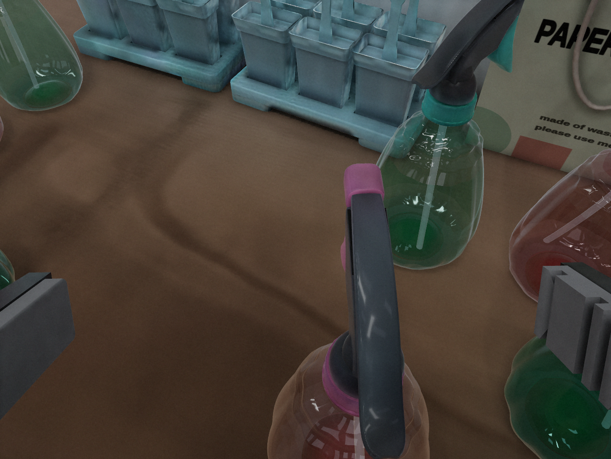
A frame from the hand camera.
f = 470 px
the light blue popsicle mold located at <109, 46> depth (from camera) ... 538 mm
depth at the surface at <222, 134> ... 476 mm
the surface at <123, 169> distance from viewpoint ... 446 mm
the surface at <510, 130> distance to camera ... 427 mm
